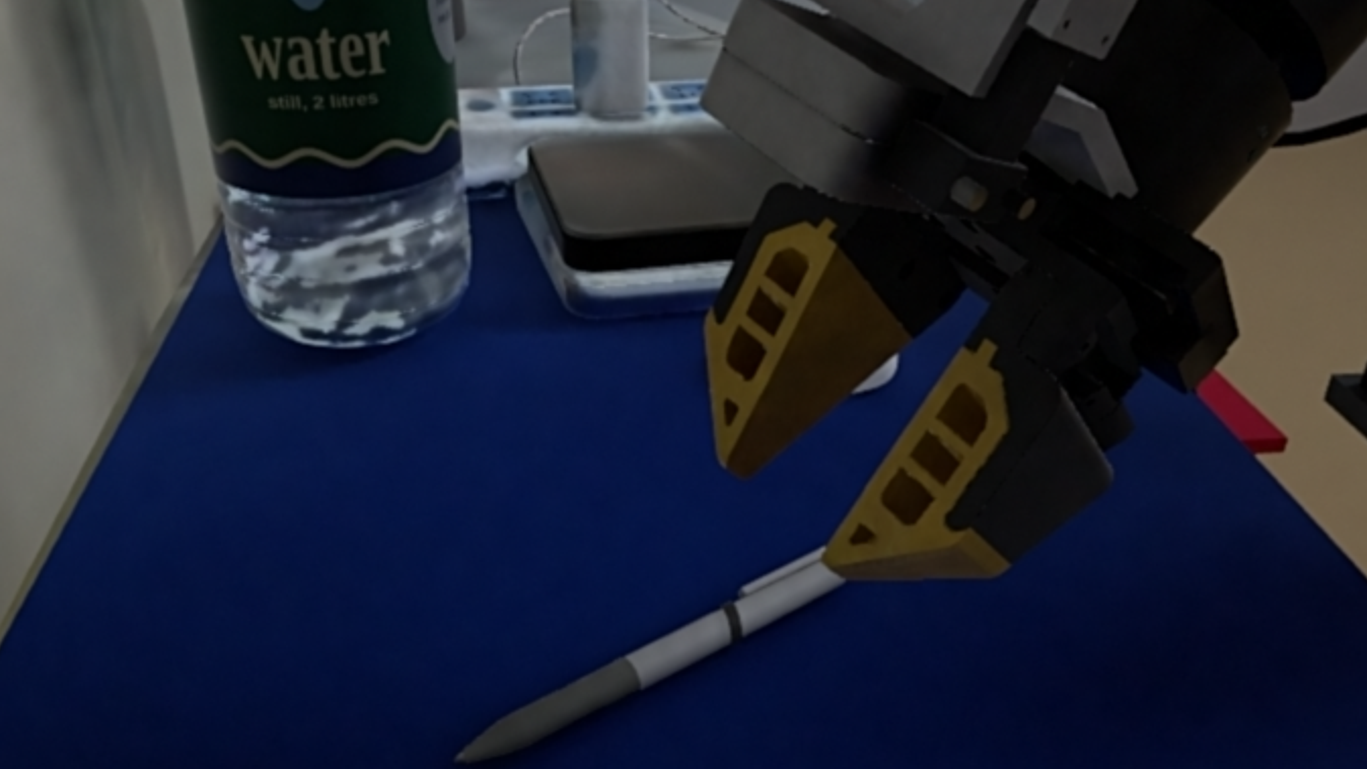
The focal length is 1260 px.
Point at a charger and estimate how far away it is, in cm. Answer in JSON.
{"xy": [621, 37], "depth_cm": 65.6}
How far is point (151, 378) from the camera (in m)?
0.51
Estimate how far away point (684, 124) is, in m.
0.68
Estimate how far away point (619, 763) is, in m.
0.33
